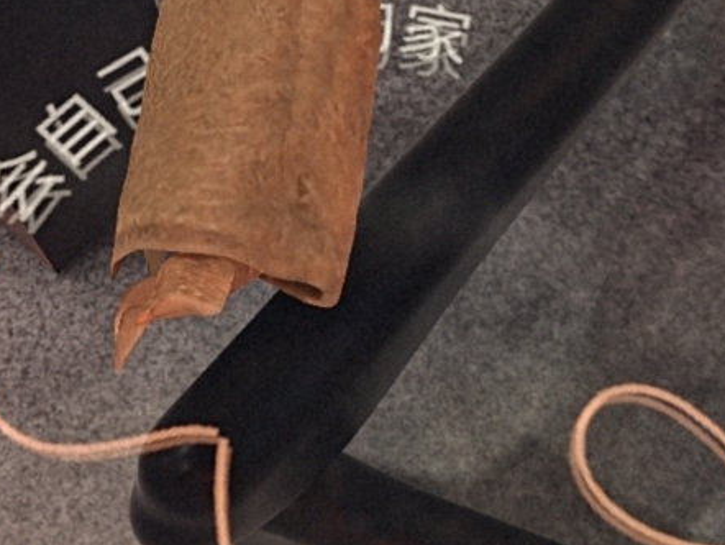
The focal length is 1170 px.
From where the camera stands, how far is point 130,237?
0.377 meters

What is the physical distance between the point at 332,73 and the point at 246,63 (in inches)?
1.12

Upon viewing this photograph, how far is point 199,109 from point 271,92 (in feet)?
0.079

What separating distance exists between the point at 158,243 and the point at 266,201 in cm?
3.7

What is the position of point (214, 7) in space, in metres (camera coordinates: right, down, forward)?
(-0.050, -0.088, 0.386)

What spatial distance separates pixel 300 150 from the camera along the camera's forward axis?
0.377 m

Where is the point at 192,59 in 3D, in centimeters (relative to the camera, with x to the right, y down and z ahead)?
(-5.6, -7.0, 38.4)

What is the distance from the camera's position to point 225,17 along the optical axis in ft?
1.256

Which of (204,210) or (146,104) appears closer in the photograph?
(204,210)

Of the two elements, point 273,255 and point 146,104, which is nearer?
point 273,255

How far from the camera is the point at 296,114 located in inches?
14.86

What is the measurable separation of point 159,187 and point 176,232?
16mm

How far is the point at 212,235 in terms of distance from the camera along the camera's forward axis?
0.364 m

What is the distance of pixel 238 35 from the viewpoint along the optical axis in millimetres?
379

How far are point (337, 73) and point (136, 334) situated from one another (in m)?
0.108

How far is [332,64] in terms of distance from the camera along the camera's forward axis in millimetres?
383

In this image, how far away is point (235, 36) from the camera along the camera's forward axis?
379 mm

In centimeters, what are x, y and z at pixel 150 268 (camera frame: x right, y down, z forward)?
(-7.5, -0.1, 40.9)

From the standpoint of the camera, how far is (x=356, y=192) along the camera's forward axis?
388 mm

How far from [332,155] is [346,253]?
33 millimetres
